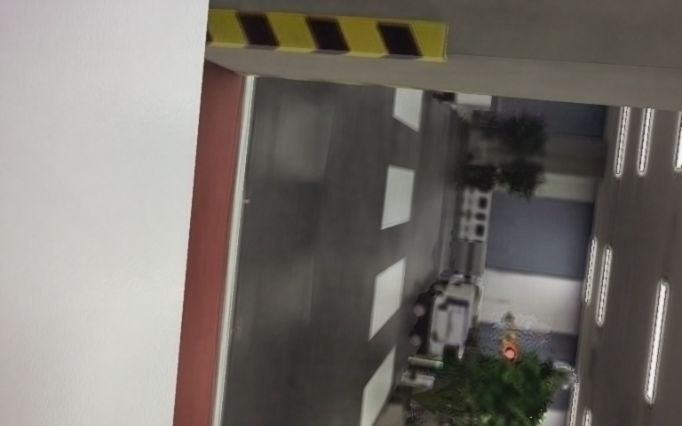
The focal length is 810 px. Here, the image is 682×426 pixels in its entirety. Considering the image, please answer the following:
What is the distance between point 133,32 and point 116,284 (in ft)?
0.427

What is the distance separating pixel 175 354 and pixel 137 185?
5.10 inches

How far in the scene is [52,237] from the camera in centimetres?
35.7

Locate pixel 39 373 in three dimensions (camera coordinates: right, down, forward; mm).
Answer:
(-135, 72, 359)

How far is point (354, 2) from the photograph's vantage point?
2040mm

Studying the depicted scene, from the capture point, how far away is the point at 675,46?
188.5cm

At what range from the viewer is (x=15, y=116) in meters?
0.321

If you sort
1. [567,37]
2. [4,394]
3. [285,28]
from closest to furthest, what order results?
1. [4,394]
2. [567,37]
3. [285,28]

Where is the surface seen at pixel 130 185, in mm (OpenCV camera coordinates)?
(-110, -15, 424)

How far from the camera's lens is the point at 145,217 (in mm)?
444

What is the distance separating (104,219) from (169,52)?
0.107 metres

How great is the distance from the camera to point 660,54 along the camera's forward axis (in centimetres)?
189.2

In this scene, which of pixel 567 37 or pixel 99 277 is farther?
pixel 567 37

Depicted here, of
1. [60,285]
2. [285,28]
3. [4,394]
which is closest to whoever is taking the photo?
[4,394]

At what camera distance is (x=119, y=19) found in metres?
0.392

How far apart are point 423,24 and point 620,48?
47.3 centimetres

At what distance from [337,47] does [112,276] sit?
169.2 centimetres

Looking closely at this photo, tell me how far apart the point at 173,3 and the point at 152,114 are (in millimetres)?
64

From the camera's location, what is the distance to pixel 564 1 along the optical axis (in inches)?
76.18

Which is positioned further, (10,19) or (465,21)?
(465,21)

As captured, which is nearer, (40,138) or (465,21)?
(40,138)

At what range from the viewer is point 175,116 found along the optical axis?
1.534ft

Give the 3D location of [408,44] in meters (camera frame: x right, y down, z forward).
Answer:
(0.167, -0.419, 2.005)
